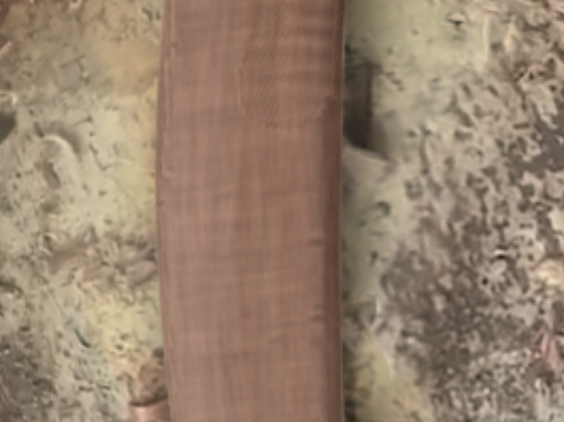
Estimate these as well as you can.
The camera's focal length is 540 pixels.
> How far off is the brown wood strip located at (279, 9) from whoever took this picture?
around 13.0 centimetres
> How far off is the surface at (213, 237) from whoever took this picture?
around 13.4 centimetres
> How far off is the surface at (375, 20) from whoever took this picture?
around 14.4 centimetres
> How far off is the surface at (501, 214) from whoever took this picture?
around 14.0 centimetres
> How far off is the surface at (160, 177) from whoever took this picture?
around 13.5 centimetres
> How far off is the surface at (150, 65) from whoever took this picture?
around 15.4 centimetres
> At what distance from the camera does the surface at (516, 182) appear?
around 14.0 centimetres
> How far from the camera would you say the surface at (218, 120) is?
around 13.3 centimetres
